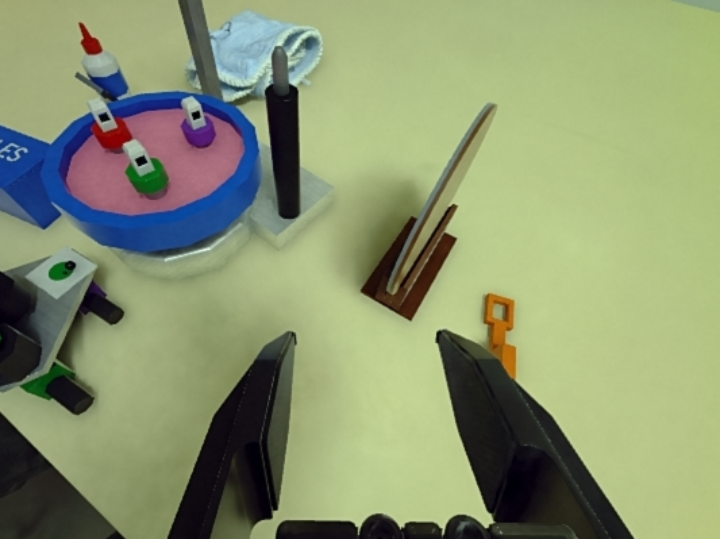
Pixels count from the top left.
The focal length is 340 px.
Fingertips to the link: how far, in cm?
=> Distance from the claw tips to the link is estimated at 20.6cm.
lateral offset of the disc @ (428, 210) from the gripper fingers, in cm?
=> The left/right displacement of the disc @ (428, 210) relative to the tool tip is 4.1cm to the right.
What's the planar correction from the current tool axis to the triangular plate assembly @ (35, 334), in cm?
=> The sideways and vertical offset from the gripper's axis to the triangular plate assembly @ (35, 334) is 20.8cm to the left and 6.1cm down.
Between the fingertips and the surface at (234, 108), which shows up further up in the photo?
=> In the photo, the surface at (234, 108) appears further up.
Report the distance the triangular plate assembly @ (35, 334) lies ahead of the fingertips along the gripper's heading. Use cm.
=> For the fingertips to be even with the triangular plate assembly, the arm must advance 7.9cm.
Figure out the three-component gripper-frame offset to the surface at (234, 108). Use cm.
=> Along the gripper's own axes, the surface at (234, 108) is offset from the fingertips by 10.1cm to the left, 7.0cm up and 23.3cm forward.
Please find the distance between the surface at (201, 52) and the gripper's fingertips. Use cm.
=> The separation between the fingertips and the surface at (201, 52) measures 31.3cm.
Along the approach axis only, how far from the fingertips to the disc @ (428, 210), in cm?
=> The approach-axis offset between the TCP and the disc @ (428, 210) is 8.4cm.
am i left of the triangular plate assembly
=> Nope
